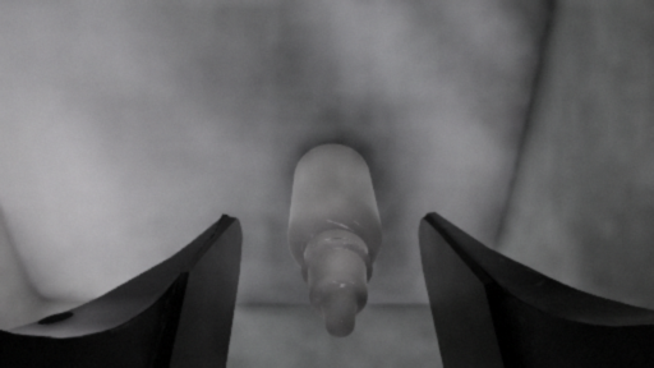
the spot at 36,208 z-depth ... 0.189 m
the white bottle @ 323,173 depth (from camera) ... 0.154 m
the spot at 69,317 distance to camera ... 0.077 m
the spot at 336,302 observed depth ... 0.113 m
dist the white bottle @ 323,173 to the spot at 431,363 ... 0.095 m
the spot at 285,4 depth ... 0.154 m
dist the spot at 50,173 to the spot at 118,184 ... 0.027 m
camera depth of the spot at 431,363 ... 0.186 m
